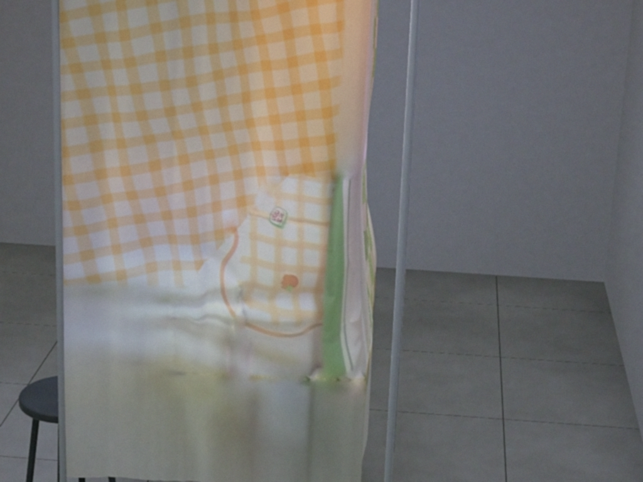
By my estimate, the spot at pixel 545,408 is 5.87m from the camera.
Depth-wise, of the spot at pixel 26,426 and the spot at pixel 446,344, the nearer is the spot at pixel 26,426.
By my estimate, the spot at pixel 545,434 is 5.66m from the camera.
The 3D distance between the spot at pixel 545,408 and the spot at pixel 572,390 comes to 0.22m.
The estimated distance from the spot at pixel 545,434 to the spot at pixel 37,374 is 1.95m.
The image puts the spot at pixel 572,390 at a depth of 6.04m.
